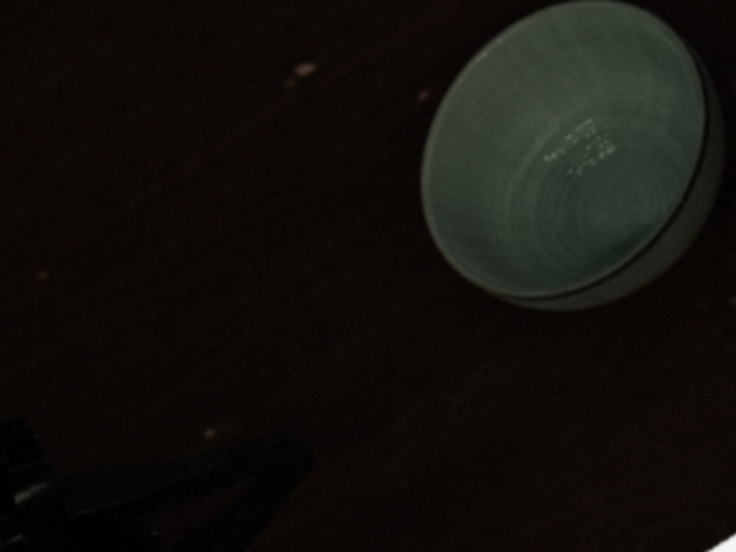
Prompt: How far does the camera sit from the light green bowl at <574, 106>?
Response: 1.73 metres

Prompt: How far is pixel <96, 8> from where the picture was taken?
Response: 1.90 metres

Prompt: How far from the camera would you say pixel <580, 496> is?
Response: 1.70 metres

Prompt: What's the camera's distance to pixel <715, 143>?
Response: 1.66 metres

